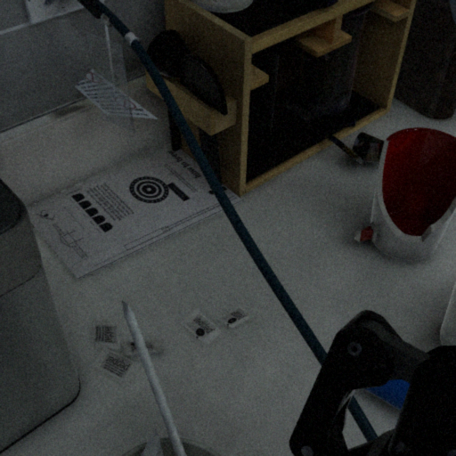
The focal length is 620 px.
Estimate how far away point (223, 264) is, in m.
0.641
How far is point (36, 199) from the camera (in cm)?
69.4
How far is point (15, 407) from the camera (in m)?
0.477
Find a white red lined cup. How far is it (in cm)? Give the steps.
Position in the image: (421, 159)
Endpoints: (394, 257), (434, 129)
Size in pixels = sqrt((434 - 394)^2 + (257 - 129)^2) = 134 px
True size ≈ 13.4 cm
Distance from the camera = focal length * true size / size in pixels = 620 * 13.4 / 134 = 62.0 cm
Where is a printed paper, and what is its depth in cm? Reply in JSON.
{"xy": [126, 207], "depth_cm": 69.3}
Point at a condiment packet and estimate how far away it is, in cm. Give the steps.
Position in the image: (108, 329)
Endpoints: (93, 334), (118, 335)
Size in pixels = sqrt((118 - 93)^2 + (335 - 334)^2) = 25 px
True size ≈ 2.3 cm
Distance from the camera = focal length * true size / size in pixels = 620 * 2.3 / 25 = 57.0 cm
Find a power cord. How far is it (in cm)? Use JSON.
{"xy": [129, 38], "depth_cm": 51.9}
